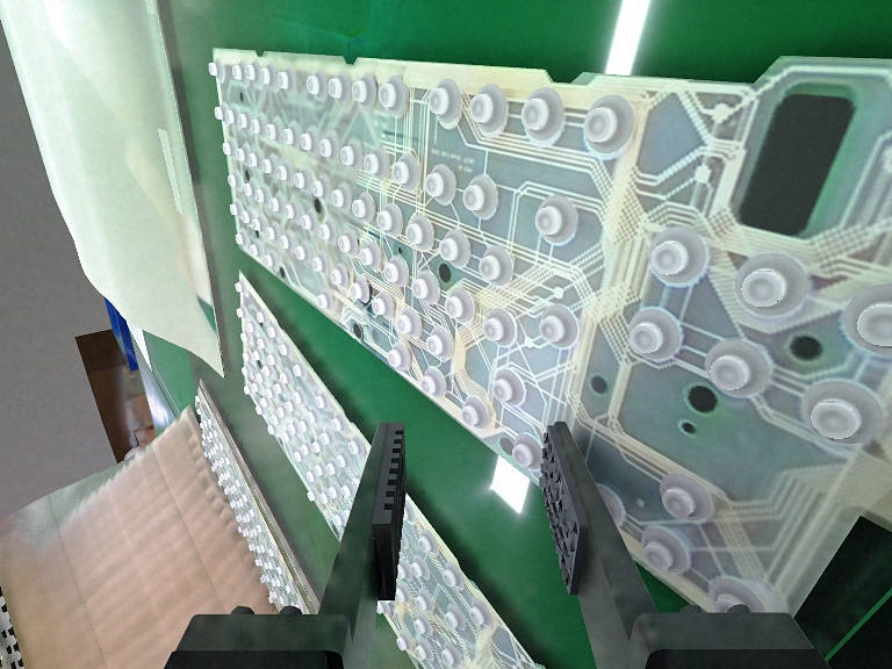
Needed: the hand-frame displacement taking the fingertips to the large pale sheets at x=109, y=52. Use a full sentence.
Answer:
To bring the fingertips to the large pale sheets at x=109, y=52, the gripper must move 10.5 inches to the left, 5.2 inches up and 12.7 inches forward.
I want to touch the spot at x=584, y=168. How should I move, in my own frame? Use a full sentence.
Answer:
To land the fingertips on the spot at x=584, y=168, translate the gripper 1.0 inches to the right, 3.1 inches up and 0.3 inches forward.
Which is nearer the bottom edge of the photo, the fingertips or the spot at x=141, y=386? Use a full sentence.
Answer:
The fingertips are nearer the bottom of the photo than the spot at x=141, y=386.
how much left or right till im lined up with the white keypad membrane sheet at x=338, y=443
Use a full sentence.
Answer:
The lateral move that lines the hand up with the white keypad membrane sheet at x=338, y=443 is 2.8 inches to the left.
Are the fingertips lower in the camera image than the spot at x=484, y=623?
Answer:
No.
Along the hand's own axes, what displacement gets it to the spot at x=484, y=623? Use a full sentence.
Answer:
Shift 0.4 inches to the right, 4.2 inches down and 1.0 inches forward.
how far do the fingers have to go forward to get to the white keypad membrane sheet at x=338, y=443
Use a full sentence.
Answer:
Looking down the gripper's axis, the fingertips are behind the white keypad membrane sheet at x=338, y=443 by 4.9 inches.
